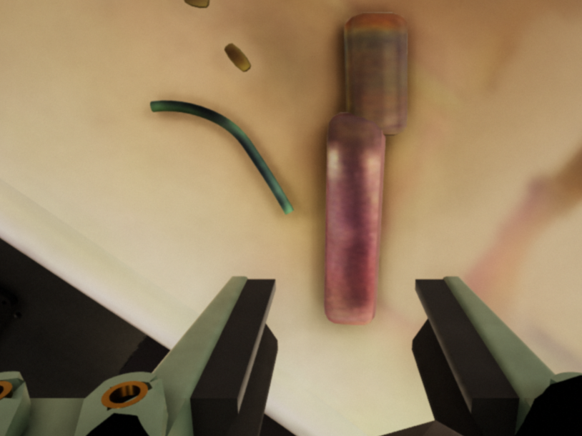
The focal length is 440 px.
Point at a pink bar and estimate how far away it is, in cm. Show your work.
Pixel: (343, 298)
Edge pixels: (335, 323), (385, 12)
Size in pixels = √((385 − 335)² + (323 − 12)²) = 315 px
True size ≈ 9.9 cm
Distance from the camera = focal length × true size ÷ size in pixels = 440 × 9.9 ÷ 315 = 13.8 cm
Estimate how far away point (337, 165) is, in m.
0.137
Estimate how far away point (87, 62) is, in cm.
13.9
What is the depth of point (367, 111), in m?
0.134
